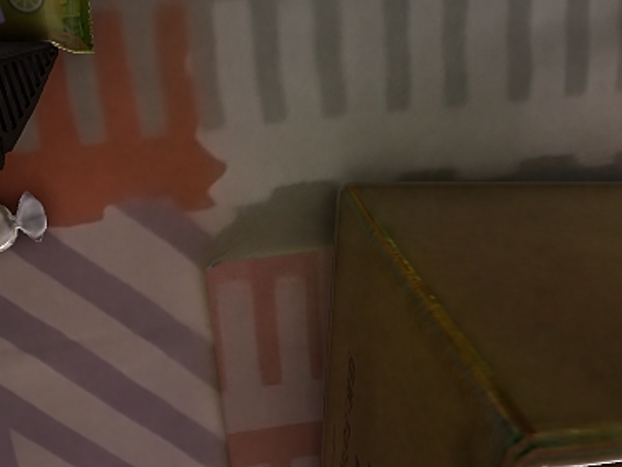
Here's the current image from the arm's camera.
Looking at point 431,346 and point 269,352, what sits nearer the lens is point 431,346.
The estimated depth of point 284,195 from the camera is 10 inches.
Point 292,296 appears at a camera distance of 11 inches.
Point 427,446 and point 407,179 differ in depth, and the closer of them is point 427,446.
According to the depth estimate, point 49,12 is 7 inches from the camera.
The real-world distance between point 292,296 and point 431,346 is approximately 5 inches.
